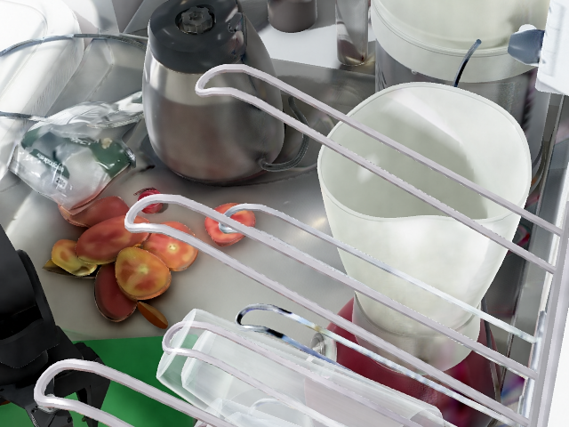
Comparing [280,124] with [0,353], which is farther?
[280,124]

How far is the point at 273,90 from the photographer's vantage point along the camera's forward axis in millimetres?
1174

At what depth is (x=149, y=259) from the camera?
111.5 centimetres

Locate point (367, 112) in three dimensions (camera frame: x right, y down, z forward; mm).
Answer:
(63, -77, 749)

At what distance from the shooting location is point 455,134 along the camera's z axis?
0.776 meters

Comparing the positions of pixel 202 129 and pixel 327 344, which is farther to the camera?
pixel 202 129

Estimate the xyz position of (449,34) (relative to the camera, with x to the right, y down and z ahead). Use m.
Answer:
(0.156, -0.169, 0.929)

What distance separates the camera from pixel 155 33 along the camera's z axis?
1.096 metres

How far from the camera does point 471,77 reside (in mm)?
961

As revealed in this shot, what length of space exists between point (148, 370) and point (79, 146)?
0.310 metres

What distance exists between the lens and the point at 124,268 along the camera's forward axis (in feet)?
3.641

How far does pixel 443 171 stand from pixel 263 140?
72.9 centimetres

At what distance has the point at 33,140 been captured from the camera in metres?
1.196

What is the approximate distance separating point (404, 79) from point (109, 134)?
0.390 meters

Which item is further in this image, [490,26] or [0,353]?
[490,26]

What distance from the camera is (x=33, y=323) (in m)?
0.798

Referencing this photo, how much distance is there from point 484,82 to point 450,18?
85 millimetres
